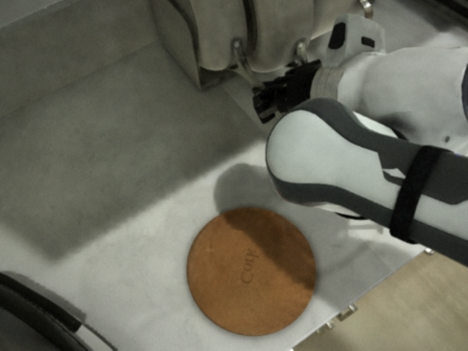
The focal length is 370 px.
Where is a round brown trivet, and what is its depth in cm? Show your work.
Position in the image: (260, 287)
Opposite edges: (186, 271), (315, 271)
Apparent size = 315 - 186 = 129 px
Real size ~ 18.4 cm
Depth = focal length * real size / apparent size = 370 * 18.4 / 129 = 52.8 cm
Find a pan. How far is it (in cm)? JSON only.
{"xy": [206, 17], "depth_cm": 55.1}
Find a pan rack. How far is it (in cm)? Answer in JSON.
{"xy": [172, 39], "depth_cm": 71.6}
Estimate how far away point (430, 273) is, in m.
1.39
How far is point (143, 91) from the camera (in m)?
0.73
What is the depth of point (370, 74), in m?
0.37
